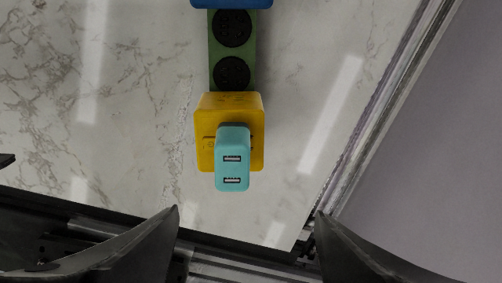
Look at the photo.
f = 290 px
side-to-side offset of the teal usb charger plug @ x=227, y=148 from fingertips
0.6 in left

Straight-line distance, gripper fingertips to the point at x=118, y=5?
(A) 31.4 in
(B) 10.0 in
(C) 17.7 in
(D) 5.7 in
(B)

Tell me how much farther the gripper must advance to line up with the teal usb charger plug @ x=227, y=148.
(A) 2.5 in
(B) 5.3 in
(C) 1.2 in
(A)

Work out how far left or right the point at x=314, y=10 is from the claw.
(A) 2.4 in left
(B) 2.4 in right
(B)

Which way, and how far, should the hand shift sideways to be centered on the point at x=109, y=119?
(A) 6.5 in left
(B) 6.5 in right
(A)

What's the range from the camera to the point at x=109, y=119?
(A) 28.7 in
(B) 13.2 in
(B)

